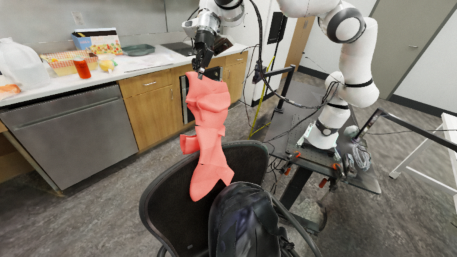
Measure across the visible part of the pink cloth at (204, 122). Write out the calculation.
Physical span ≈ 42.9 cm
Edge pixels: (202, 76), (208, 192)
Span in the image = √((208 - 202)² + (192 - 76)²) = 116 px
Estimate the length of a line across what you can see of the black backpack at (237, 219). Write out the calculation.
Physical span ≈ 26.9 cm
Edge pixels: (209, 219), (279, 219)
Span in the image = 279 - 209 = 70 px
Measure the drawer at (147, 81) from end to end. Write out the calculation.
Physical span ≈ 45.2 cm
Edge pixels: (119, 89), (171, 76)
Span in the image = √((171 - 119)² + (89 - 76)²) = 54 px
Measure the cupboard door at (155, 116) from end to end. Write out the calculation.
Physical span ≈ 45.6 cm
Edge pixels: (130, 124), (175, 110)
Span in the image = √((175 - 130)² + (124 - 110)²) = 47 px
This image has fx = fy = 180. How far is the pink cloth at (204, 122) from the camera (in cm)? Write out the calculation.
Distance = focal length × physical span / span in the image = 180 × 42.9 / 116 = 66.6 cm
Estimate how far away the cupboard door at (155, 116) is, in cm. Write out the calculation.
Distance = focal length × physical span / span in the image = 180 × 45.6 / 47 = 174.6 cm
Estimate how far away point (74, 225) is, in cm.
125.9
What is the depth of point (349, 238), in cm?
138.1
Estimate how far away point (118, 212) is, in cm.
136.3
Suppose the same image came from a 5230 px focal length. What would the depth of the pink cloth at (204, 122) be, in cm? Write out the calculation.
Distance = focal length × physical span / span in the image = 5230 × 42.9 / 116 = 1934.2 cm
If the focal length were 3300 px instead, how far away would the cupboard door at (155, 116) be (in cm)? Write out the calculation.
Distance = focal length × physical span / span in the image = 3300 × 45.6 / 47 = 3201.7 cm
